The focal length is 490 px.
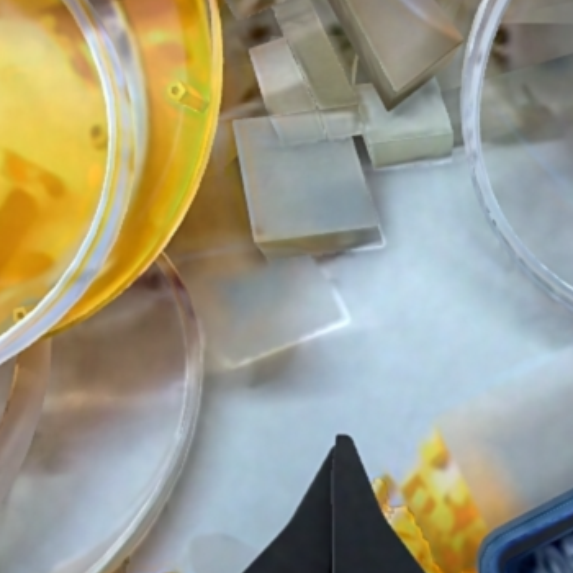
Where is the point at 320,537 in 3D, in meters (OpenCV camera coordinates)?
(0.005, 0.036, 0.072)

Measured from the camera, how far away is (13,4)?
0.201 metres

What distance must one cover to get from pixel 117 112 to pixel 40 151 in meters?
0.065

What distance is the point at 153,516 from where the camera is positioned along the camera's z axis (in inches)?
8.26

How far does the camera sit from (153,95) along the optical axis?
0.620 feet

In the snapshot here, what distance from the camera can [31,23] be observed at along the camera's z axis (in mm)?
200

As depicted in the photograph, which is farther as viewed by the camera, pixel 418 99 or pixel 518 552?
pixel 418 99

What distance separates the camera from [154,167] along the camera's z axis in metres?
0.193

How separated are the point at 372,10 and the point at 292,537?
20.8cm

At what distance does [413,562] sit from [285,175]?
0.191 meters

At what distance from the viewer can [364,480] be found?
8.4 centimetres

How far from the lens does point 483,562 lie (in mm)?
123

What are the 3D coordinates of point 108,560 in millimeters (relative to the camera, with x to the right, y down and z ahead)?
(-65, 103, 199)

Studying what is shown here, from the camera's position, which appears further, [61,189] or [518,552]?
[61,189]

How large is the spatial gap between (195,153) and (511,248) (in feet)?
0.400

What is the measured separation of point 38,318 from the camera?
6.35 inches

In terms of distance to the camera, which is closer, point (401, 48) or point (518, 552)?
point (518, 552)
